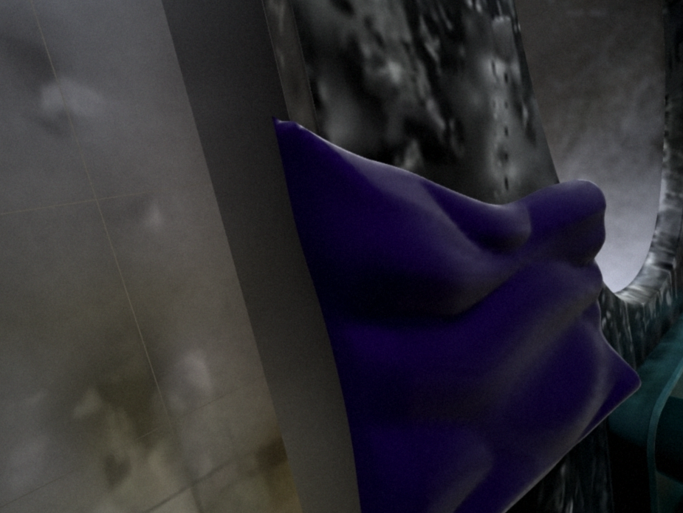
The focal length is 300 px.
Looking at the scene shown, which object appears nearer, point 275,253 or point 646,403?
point 275,253

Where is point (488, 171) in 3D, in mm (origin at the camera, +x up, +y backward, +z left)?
(38, -137, -65)

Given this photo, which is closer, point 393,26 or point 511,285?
point 393,26

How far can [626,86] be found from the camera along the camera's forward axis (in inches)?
14.55

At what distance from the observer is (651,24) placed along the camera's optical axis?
0.347m

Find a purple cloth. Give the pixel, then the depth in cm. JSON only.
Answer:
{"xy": [507, 313], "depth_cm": 12.1}

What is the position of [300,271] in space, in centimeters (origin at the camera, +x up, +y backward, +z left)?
(-0.7, -14.5, 2.1)

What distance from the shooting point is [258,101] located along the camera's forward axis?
0.131m

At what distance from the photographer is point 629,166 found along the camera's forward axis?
14.35 inches

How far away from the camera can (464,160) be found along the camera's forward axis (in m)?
0.128

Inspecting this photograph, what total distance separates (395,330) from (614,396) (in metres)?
0.146

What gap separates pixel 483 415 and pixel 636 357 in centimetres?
21.9

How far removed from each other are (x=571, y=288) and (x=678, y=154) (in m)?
0.336

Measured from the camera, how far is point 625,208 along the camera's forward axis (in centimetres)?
35.6

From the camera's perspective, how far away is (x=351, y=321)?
0.291 ft

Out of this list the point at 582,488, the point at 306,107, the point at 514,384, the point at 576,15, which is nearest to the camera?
the point at 306,107

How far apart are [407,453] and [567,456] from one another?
0.495 feet

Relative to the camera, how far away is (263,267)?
192mm
